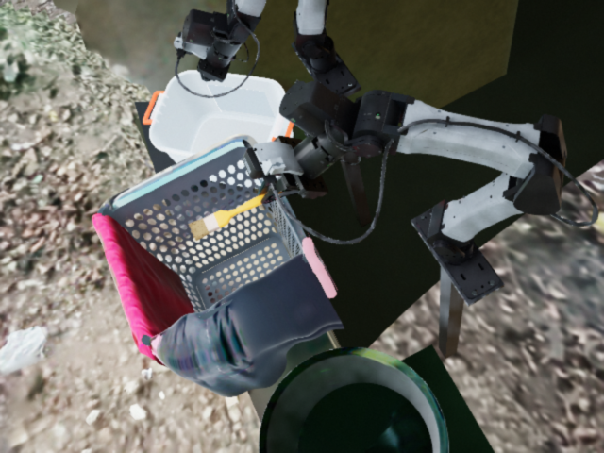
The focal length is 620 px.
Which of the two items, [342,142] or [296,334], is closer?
[342,142]

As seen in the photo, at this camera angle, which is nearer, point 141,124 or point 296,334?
point 296,334

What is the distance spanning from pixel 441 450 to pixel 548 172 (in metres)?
0.524

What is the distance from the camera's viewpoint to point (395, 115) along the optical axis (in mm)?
851

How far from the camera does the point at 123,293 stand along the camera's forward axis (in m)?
1.109

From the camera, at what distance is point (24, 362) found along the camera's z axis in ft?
7.772

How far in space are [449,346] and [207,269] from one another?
82.3cm

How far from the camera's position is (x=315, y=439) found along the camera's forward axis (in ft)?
4.347

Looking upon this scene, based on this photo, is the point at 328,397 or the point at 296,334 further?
the point at 328,397

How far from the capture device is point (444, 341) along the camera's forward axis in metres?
1.849

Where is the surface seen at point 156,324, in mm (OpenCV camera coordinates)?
(-268, 179, 1142)

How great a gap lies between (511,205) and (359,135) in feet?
0.860

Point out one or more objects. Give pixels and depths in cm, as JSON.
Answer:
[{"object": "dark cloth", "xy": [239, 357], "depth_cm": 107.8}, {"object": "bright pink cloth", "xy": [146, 294], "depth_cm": 117.9}, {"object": "small white scrap", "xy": [31, 344], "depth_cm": 240.1}, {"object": "small yellow paint brush", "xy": [203, 226], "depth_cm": 101.5}, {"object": "grey plastic laundry basket", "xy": [120, 210], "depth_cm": 123.2}]

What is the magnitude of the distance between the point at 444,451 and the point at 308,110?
621 mm

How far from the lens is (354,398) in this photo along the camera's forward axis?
4.408 feet

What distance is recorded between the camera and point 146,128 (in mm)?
1725

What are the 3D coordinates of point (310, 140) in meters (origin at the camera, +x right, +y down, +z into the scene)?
(0.013, -0.128, 0.925)

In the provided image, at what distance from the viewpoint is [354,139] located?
860 mm
